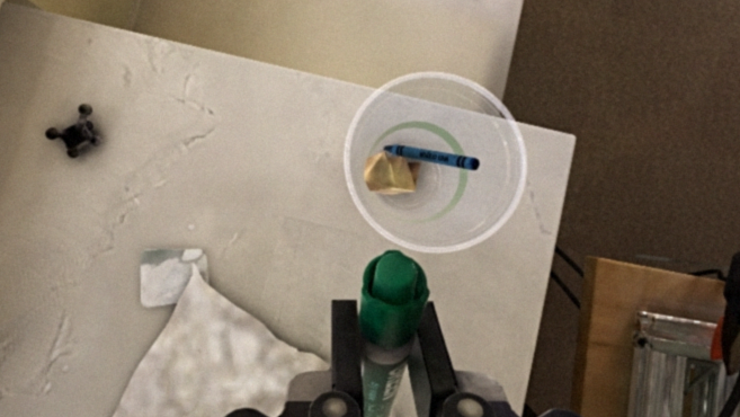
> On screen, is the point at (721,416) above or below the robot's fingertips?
In the image, the point at (721,416) is below the robot's fingertips.
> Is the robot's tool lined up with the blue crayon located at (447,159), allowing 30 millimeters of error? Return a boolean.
false
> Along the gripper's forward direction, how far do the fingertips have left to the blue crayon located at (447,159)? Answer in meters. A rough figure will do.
Close to 0.16 meters.
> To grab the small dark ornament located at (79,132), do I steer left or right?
Confirmed: left.
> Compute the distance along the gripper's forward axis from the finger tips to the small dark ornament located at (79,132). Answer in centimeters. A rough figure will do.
21 centimeters ahead.
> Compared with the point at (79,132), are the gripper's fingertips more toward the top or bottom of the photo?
The gripper's fingertips are nearer the bottom of the photo than the point at (79,132).
